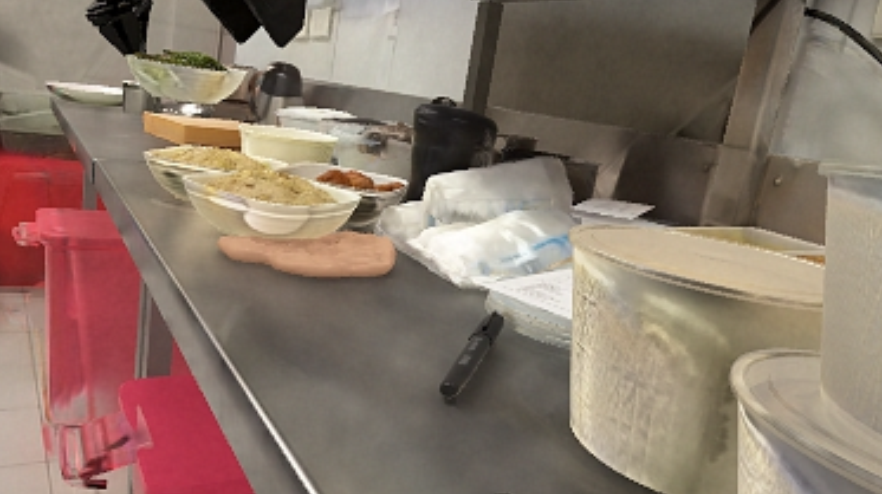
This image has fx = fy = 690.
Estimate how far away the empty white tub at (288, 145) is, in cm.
91.3
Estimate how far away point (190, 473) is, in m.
0.822
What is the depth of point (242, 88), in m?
1.846
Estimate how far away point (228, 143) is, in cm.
133.7
